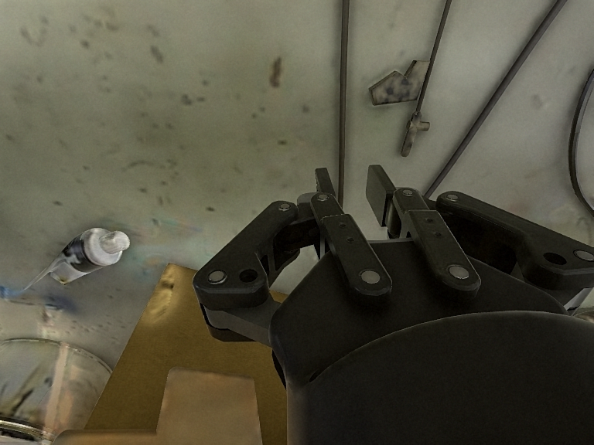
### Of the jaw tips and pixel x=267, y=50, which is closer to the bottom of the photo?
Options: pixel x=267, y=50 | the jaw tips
the jaw tips

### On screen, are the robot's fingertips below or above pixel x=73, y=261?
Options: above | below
above

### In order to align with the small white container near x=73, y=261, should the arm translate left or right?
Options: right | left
left

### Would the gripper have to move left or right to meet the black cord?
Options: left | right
right

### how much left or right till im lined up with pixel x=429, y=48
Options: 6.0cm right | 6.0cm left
6.0cm right

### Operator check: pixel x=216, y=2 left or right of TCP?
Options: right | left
left

